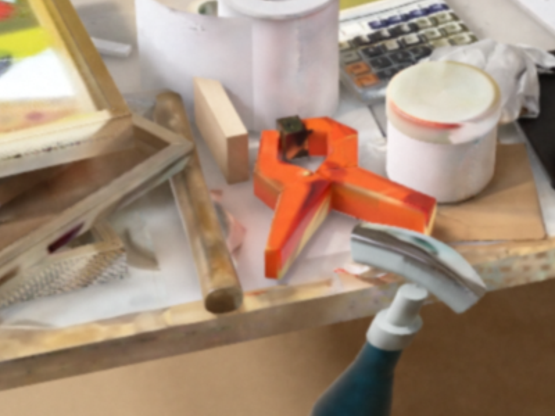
| camera depth of the orange spring clamp at (305, 190) | 1.42m. |
| the brown cylindrical rod at (215, 262) depth | 1.37m. |
| nearer to lens (the spot at (2, 201) / the spot at (311, 380)) | The spot at (2, 201). |
| the white paper towel roll at (265, 22) z distance from camera | 1.46m. |
| the white round jar at (450, 169) camera range | 1.43m. |
| depth at the spot at (512, 68) | 1.51m. |
| measured distance the orange spring clamp at (305, 190) to the brown cylindrical rod at (215, 262) | 0.09m. |
